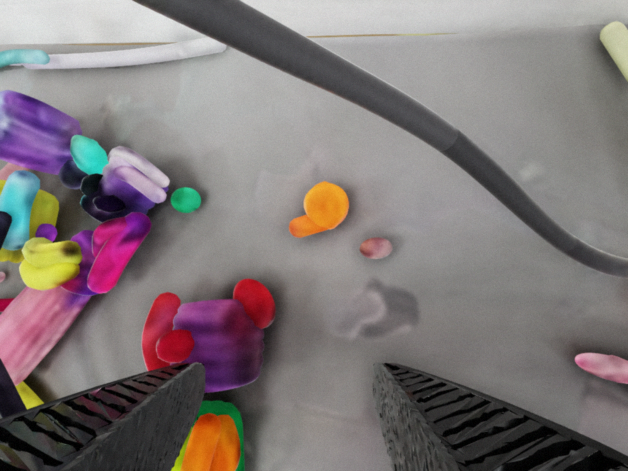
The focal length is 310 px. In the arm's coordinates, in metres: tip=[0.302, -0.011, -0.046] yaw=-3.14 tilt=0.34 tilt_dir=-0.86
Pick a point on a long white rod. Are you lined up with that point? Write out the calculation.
Long white rod: at (150, 52)
Where the gripper would land: (309, 354)
Error right in the image ≈ -0.081 m
Error up in the image ≈ 0.136 m
Image right, in the arm's axes = (cos(yaw), sin(yaw)) = (cos(-3.14), sin(-3.14)) = (-1.000, -0.002)
Image up, in the arm's axes = (-sin(yaw), cos(yaw)) = (0.002, -1.000)
Move = error right × image right + error up × image up = -0.081 × (-1.000, -0.002) + 0.136 × (0.002, -1.000) = (0.081, -0.136) m
Goal = tip + move = (0.302, -0.011) + (0.081, -0.136) = (0.383, -0.147) m
Distance to move = √(0.081² + (-0.136)²) = 0.158 m
Lined up (within 0.02 m)? 0.158 ≥ 0.02, so no
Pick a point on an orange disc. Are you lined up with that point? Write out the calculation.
Orange disc: at (327, 211)
Where the gripper would land: (309, 354)
Error right in the image ≈ 0.009 m
Error up in the image ≈ 0.048 m
Image right, in the arm's axes = (cos(yaw), sin(yaw)) = (cos(-3.14), sin(-3.14)) = (-1.000, -0.002)
Image up, in the arm's axes = (-sin(yaw), cos(yaw)) = (0.002, -1.000)
Move = error right × image right + error up × image up = 0.009 × (-1.000, -0.002) + 0.048 × (0.002, -1.000) = (-0.009, -0.048) m
Goal = tip + move = (0.302, -0.011) + (-0.009, -0.048) = (0.293, -0.059) m
Distance to move = √((-0.009)² + (-0.048)²) = 0.049 m
Lined up (within 0.02 m)? 0.049 ≥ 0.02, so no
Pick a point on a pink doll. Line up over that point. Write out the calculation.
Pink doll: at (54, 295)
Where the gripper would land: (309, 354)
Error right in the image ≈ -0.096 m
Error up in the image ≈ 0.020 m
Image right, in the arm's axes = (cos(yaw), sin(yaw)) = (cos(-3.14), sin(-3.14)) = (-1.000, -0.002)
Image up, in the arm's axes = (-sin(yaw), cos(yaw)) = (0.002, -1.000)
Move = error right × image right + error up × image up = -0.096 × (-1.000, -0.002) + 0.020 × (0.002, -1.000) = (0.096, -0.020) m
Goal = tip + move = (0.302, -0.011) + (0.096, -0.020) = (0.398, -0.031) m
Distance to move = √(0.096² + (-0.020)²) = 0.098 m
Already lined up (within 0.02 m)? 0.098 ≥ 0.02, so no
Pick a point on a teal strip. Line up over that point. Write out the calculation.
Teal strip: at (5, 61)
Where the gripper would land: (309, 354)
Error right in the image ≈ -0.170 m
Error up in the image ≈ 0.143 m
Image right, in the arm's axes = (cos(yaw), sin(yaw)) = (cos(-3.14), sin(-3.14)) = (-1.000, -0.002)
Image up, in the arm's axes = (-sin(yaw), cos(yaw)) = (0.002, -1.000)
Move = error right × image right + error up × image up = -0.170 × (-1.000, -0.002) + 0.143 × (0.002, -1.000) = (0.170, -0.143) m
Goal = tip + move = (0.302, -0.011) + (0.170, -0.143) = (0.472, -0.154) m
Distance to move = √(0.170² + (-0.143)²) = 0.222 m
Already lined up (within 0.02 m)? 0.222 ≥ 0.02, so no
